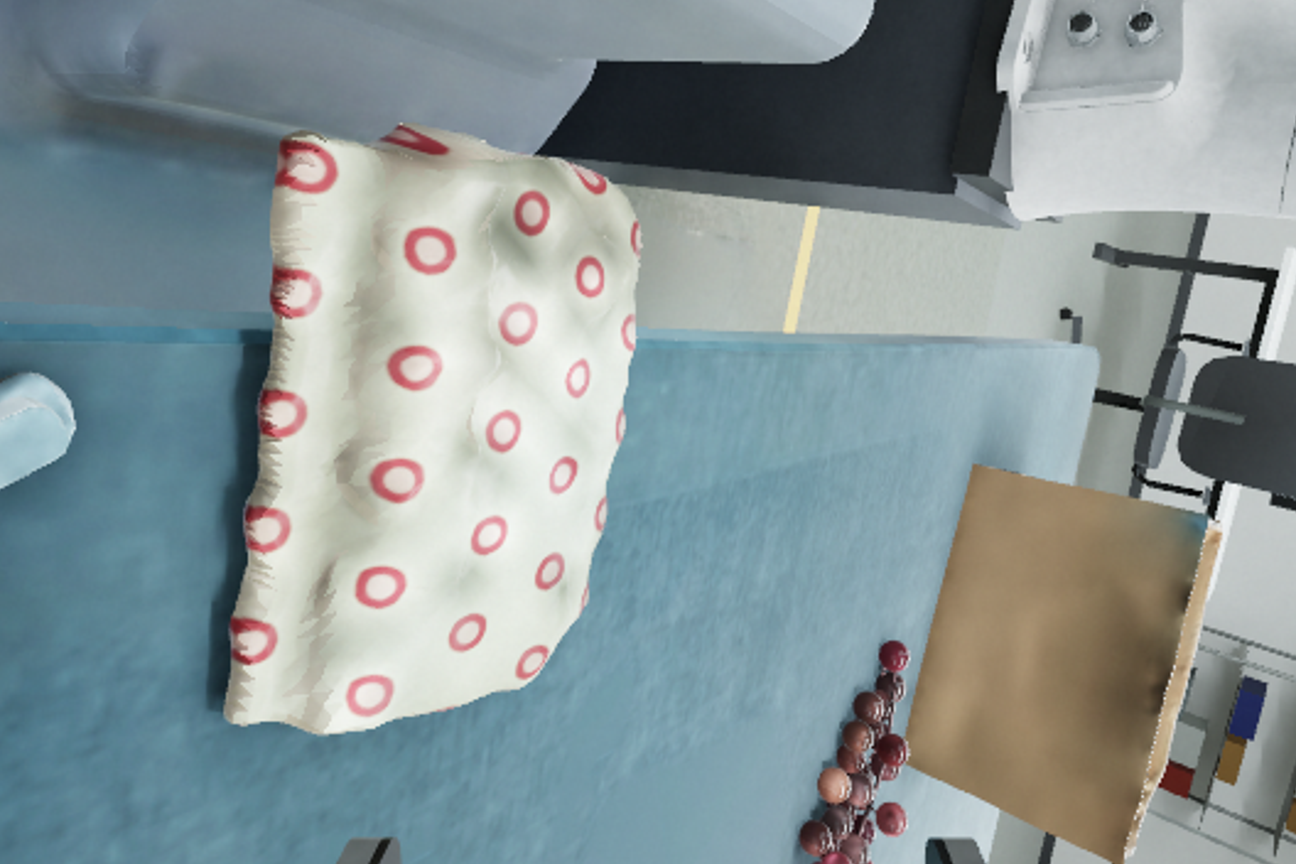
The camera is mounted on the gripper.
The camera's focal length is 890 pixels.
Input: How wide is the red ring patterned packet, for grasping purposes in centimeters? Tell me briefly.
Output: The breadth of the red ring patterned packet is about 9.4 centimetres.
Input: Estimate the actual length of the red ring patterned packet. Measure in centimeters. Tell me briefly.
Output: The longest visible dimension of the red ring patterned packet is 14.3 centimetres.
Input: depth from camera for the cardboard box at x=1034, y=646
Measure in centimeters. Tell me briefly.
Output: Measured from the camera, the cardboard box at x=1034, y=646 is 62.6 centimetres away.
